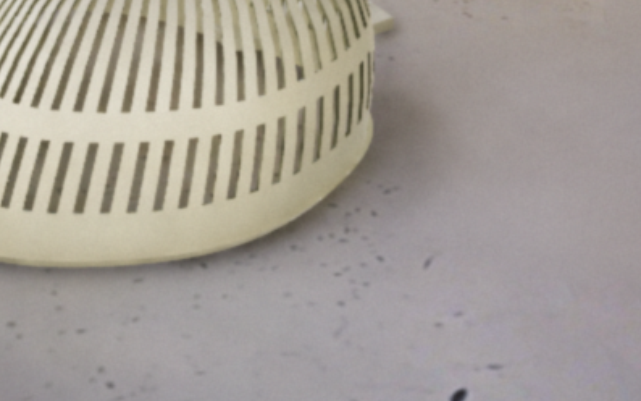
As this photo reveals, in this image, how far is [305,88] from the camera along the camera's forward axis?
0.95m

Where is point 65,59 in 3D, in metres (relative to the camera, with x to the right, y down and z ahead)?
(-0.107, -0.059, 0.927)

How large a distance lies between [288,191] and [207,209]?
3.9 centimetres

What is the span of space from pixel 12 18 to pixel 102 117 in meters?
0.06

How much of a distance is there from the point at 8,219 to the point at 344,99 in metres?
0.16

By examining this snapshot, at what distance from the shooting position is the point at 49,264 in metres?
0.94

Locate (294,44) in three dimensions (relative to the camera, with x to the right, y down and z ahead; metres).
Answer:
(-0.012, -0.075, 1.074)

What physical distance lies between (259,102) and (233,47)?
0.084 feet

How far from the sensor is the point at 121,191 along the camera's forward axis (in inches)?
36.67

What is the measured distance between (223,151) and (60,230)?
0.08 meters

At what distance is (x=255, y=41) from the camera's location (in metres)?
1.08

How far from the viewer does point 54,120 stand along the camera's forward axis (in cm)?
92.6

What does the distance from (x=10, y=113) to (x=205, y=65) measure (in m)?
0.09

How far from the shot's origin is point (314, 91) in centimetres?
95.3

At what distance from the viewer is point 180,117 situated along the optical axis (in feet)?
3.04

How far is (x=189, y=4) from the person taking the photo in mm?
934

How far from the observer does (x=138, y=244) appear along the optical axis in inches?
37.00

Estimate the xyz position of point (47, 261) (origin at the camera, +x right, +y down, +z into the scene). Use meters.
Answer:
(-0.116, 0.026, 0.938)
